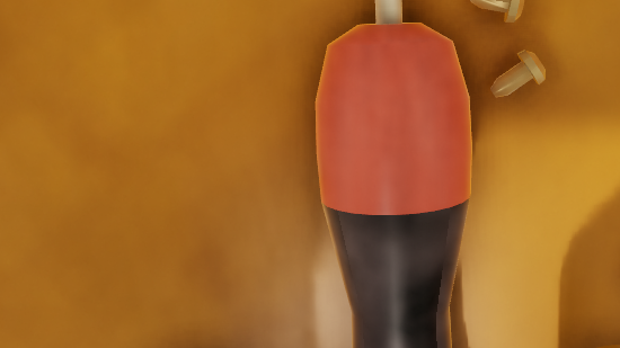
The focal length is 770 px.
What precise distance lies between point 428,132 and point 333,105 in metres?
0.015

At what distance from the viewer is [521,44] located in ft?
0.443

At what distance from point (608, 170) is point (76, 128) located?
9.9 cm

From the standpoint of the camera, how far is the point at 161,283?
15.5 cm

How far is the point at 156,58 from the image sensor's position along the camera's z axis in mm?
145

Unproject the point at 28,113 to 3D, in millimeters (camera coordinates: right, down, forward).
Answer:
(-51, -11, 151)

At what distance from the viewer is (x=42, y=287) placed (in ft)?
0.520

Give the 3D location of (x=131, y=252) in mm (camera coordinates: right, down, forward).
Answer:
(-34, 15, 154)

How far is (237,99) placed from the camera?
145 millimetres

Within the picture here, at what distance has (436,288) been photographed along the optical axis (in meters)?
0.123

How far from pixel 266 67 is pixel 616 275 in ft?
0.251

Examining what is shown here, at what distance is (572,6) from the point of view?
13.2 centimetres

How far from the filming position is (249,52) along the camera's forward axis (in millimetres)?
142

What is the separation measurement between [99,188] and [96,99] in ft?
0.055

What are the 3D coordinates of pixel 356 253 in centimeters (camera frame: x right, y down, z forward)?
(0.7, 1.3, 12.2)

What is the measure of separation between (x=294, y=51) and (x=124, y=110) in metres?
0.033

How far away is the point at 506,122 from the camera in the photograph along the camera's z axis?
13.8 cm
